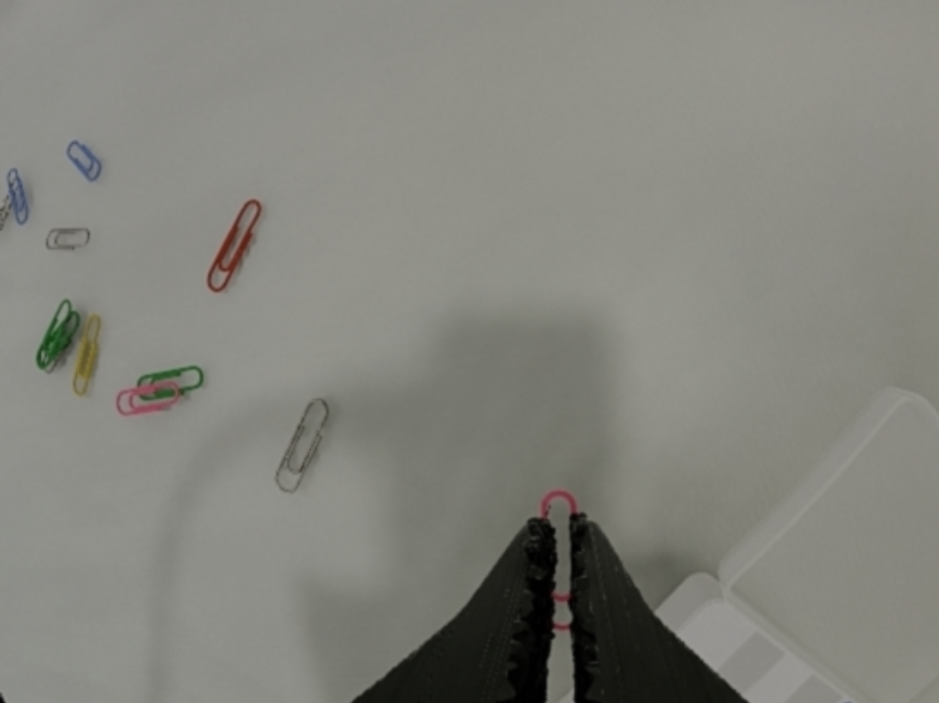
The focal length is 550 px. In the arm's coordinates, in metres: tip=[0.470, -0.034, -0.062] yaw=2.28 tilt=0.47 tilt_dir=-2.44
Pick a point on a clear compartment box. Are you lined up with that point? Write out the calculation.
Clear compartment box: at (917, 525)
Spot straight below the gripper: (563, 502)
Gap right in the picture ≈ 0.086 m
Gap up in the picture ≈ -0.006 m
Picture right, in the arm's axes = (cos(yaw), sin(yaw)) = (cos(2.28), sin(2.28)) = (-0.651, 0.759)
Picture up, in the arm's axes = (-sin(yaw), cos(yaw)) = (-0.759, -0.651)
Move = gap right × picture right + gap up × picture up = 0.086 × (-0.651, 0.759) + (-0.006) × (-0.759, -0.651) = (-0.051, 0.069) m
New position = tip + move = (0.470, -0.034) + (-0.051, 0.069) = (0.419, 0.035) m
Length of the move = √((-0.051)² + 0.069²) = 0.086 m
Lined up (within 0.02 m)? 0.086 ≥ 0.02, so no
